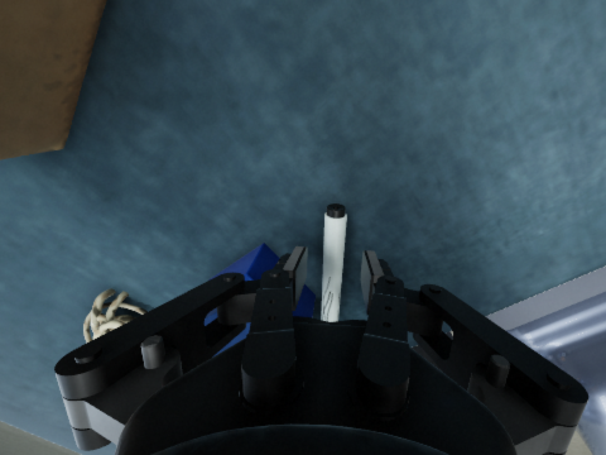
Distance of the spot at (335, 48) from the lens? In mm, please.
~134 millimetres.

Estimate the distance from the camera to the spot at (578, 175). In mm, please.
~136 millimetres.

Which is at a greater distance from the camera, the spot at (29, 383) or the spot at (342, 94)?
The spot at (29, 383).

